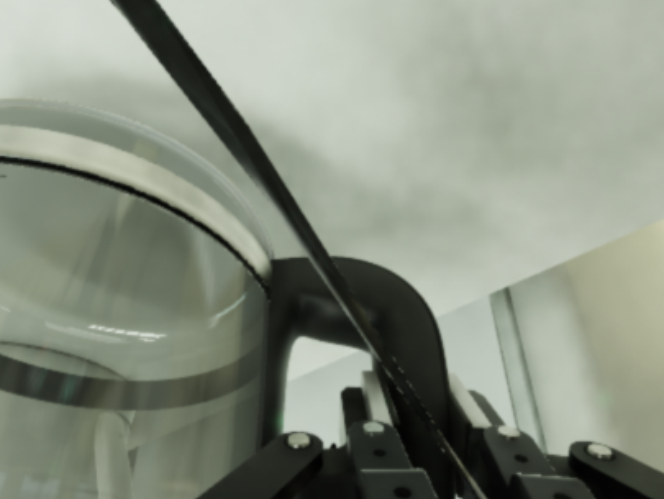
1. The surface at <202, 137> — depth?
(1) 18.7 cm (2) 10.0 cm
(1)
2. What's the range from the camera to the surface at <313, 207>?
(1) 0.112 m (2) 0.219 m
(2)
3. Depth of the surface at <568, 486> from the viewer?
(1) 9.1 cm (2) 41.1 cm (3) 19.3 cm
(1)
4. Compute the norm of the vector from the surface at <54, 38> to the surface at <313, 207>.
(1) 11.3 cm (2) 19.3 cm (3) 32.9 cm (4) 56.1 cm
(1)
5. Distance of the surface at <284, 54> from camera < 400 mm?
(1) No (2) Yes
(2)
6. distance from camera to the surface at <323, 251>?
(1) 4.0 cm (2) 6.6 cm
(2)
